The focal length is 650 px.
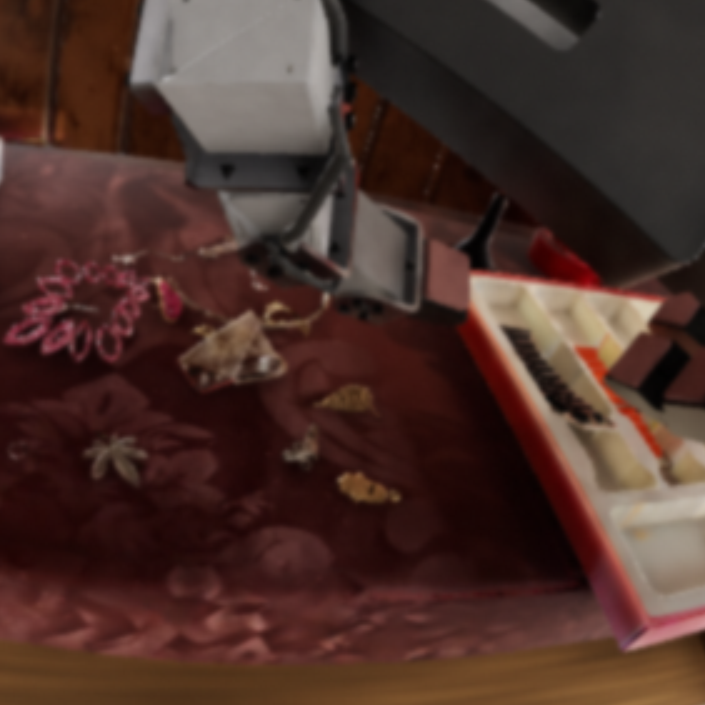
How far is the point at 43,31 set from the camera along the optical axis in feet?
1.164

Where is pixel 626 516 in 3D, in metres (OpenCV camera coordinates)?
(0.120, 0.070, 0.261)

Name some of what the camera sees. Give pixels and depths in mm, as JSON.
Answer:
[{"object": "pink jewelry", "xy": [46, 318], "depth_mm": 256}]

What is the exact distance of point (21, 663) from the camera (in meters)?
0.431

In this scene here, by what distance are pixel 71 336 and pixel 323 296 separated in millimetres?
139

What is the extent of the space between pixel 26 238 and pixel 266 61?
255 mm

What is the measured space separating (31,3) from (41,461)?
309 mm

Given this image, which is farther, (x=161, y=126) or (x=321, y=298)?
(x=161, y=126)

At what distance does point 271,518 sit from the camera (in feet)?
0.732

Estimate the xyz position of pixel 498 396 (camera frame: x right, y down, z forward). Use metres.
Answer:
(0.072, 0.021, 0.314)

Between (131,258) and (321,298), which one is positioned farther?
(321,298)

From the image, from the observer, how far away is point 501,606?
0.757 feet

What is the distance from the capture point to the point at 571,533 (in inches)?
9.98

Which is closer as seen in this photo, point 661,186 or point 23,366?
point 661,186

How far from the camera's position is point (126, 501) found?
0.210 metres

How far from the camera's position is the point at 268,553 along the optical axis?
0.211m

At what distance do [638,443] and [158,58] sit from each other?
0.881 feet

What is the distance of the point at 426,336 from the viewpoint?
0.343 meters
